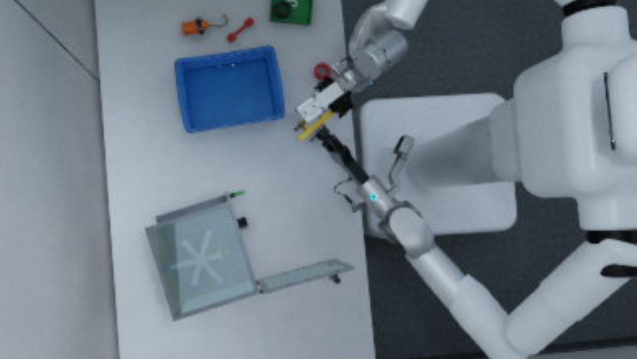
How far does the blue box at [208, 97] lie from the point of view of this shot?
approx. 135.5 cm
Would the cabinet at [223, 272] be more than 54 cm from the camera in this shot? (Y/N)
Y
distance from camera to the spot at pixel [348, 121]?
approx. 141.3 cm
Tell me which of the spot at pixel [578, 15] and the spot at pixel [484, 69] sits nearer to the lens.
the spot at pixel [578, 15]
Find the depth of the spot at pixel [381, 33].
approx. 104.9 cm
